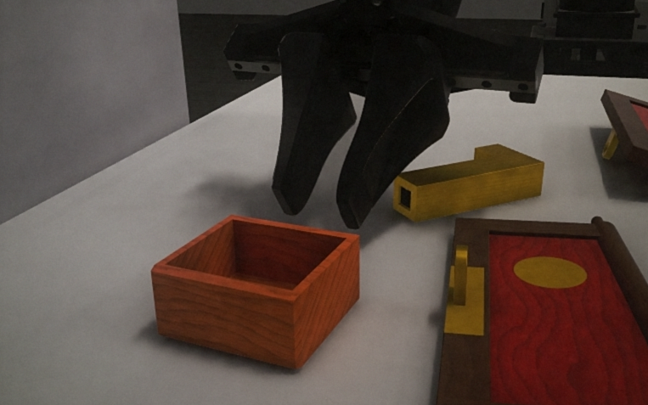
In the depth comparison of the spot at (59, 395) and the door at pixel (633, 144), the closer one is the spot at (59, 395).
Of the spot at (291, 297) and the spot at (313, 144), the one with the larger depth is the spot at (313, 144).
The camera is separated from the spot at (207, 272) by 255 mm.
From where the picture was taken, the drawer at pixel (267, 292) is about 211 mm away.
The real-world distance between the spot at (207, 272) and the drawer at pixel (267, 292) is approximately 50 mm.
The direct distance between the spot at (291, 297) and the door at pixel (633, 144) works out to 215 mm.
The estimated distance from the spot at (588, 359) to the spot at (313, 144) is 141 mm.
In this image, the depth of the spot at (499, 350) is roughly 214 mm.
